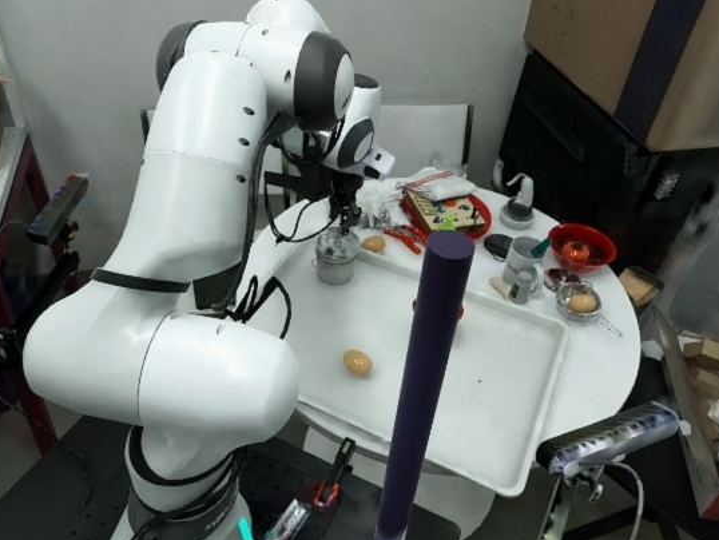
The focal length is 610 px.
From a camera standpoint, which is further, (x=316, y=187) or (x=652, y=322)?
(x=652, y=322)

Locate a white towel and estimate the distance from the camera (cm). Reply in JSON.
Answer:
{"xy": [437, 186], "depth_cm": 152.7}

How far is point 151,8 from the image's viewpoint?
172.9cm

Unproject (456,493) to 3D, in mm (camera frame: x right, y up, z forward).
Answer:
(285, -659, 1802)

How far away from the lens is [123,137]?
197.1 cm

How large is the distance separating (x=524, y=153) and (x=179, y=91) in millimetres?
1774

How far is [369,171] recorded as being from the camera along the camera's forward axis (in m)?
1.14

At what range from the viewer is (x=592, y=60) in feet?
5.63

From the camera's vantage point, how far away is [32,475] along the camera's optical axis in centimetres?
87.6

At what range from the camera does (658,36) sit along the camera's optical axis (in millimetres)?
1457

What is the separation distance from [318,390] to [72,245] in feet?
4.79

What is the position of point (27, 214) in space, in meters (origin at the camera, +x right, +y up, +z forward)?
(-1.147, 0.192, 2.075)

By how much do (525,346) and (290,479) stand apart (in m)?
0.61

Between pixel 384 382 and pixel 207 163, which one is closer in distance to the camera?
pixel 207 163

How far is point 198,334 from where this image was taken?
0.53 metres

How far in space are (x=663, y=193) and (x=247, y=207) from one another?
1.51 meters

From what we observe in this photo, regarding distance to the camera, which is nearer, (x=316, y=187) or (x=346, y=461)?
(x=346, y=461)

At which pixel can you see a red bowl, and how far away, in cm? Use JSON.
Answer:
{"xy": [610, 257], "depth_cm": 146.0}

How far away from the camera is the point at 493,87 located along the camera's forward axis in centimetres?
218.7
